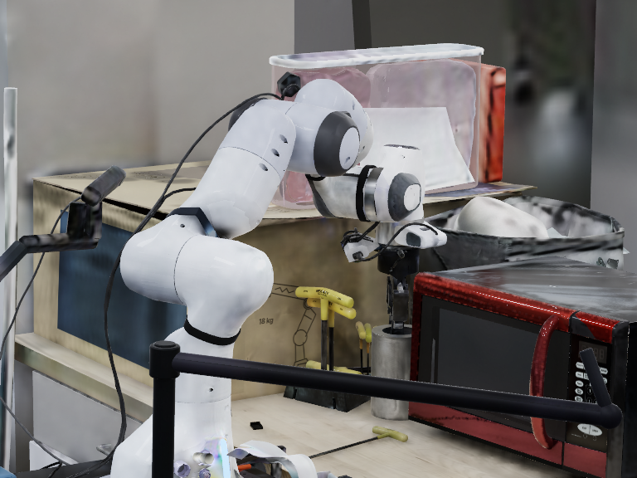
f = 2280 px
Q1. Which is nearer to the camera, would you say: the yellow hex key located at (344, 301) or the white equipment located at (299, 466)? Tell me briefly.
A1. the white equipment

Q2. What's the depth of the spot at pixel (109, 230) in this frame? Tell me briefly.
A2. Approximately 437 cm.

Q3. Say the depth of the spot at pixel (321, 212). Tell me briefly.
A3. 403 cm.

